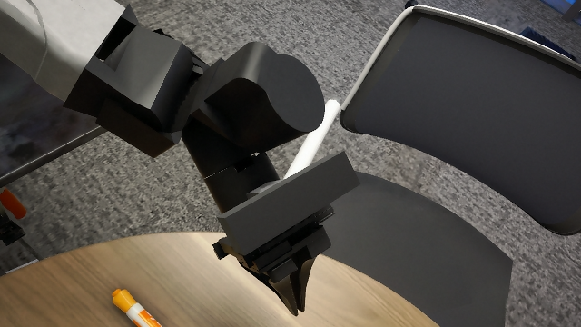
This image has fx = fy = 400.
From the viewpoint of this photo, the orange marker at (138, 319) is 46.4 cm away.
Between the orange marker at (138, 319) and the surface at (42, 170), the distance is 107.7 cm.
Taking depth into account, the surface at (104, 111) and the surface at (445, 193) are 145.0 cm apart.
The surface at (42, 170) appears at a camera distance of 131.9 cm.
The surface at (171, 270) lies at a distance from the surface at (109, 265) of about 7.6 cm.
